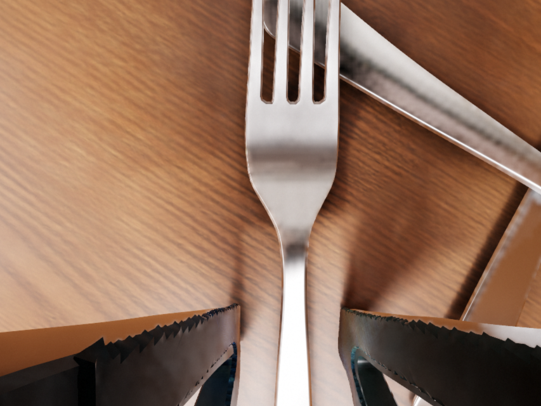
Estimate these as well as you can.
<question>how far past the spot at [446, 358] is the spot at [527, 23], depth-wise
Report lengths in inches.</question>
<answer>1.7 in</answer>
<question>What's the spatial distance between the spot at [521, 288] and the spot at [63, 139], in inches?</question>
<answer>5.5 in</answer>
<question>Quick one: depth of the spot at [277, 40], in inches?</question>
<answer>2.6 in</answer>
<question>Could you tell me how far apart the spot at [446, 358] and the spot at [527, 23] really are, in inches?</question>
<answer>3.9 in</answer>
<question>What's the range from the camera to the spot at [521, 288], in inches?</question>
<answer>3.0 in</answer>
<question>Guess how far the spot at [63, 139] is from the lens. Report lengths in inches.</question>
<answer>3.2 in</answer>
